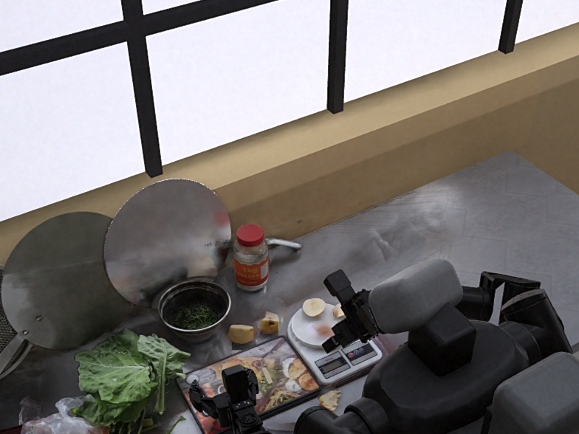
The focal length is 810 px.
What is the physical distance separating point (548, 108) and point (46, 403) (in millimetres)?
1865

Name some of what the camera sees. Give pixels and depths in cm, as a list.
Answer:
- large green leaf (120,366): 191.1 cm
- round steel pan (168,235): 211.5 cm
- clear container (252,257): 216.2 cm
- round grey metal pan (67,281): 200.8 cm
- bowl (179,291): 215.8 cm

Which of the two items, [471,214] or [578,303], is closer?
[578,303]

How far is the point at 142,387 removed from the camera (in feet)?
6.104

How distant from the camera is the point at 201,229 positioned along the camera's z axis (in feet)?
7.106

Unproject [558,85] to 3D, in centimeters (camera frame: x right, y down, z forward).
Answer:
(90.1, -43.9, 272.2)

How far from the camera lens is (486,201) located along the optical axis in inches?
100.51

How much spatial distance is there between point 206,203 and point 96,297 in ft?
1.230

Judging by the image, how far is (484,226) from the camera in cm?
245.8

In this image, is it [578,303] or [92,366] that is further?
[578,303]

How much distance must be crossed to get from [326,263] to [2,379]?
92.2 cm

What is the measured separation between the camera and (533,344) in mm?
1436

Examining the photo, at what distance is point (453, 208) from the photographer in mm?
2525

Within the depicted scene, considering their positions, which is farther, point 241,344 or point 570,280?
point 570,280

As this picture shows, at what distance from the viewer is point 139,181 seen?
218.0 centimetres

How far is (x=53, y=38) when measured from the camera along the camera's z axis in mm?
1860

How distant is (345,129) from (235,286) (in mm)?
559

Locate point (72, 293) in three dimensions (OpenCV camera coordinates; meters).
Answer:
(-0.543, 0.192, 2.025)
